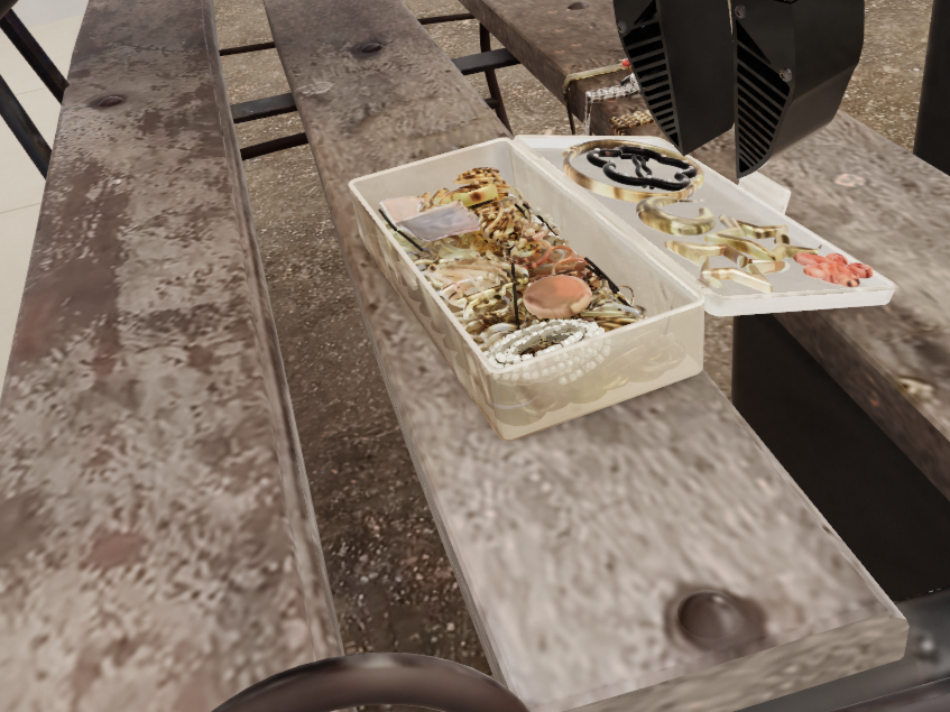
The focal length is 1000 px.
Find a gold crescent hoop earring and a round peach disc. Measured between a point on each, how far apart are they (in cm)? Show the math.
Gold crescent hoop earring: pixel (706, 220), depth ≈ 35.5 cm
Round peach disc: pixel (572, 298), depth ≈ 32.8 cm
Gap across the image ≈ 5.8 cm
Depth gap = 35.5 - 32.8 = 2.7 cm
Distance = √(gap across the image² + depth gap²) = √(5.8² + 2.7²) = 6.4 cm
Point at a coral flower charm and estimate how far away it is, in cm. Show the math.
Position in the image: (840, 273)
Edge pixels: (793, 258), (870, 277)
Apparent size = √((870 - 793)² + (277 - 258)²) = 79 px
Physical size ≈ 2.6 cm
Depth = focal length × physical size / apparent size = 1000 × 2.6 / 79 = 32.9 cm
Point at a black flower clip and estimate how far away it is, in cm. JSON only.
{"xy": [644, 155], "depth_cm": 42.6}
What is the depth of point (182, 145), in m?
0.53
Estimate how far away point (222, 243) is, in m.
0.43
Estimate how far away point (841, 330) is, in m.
0.32
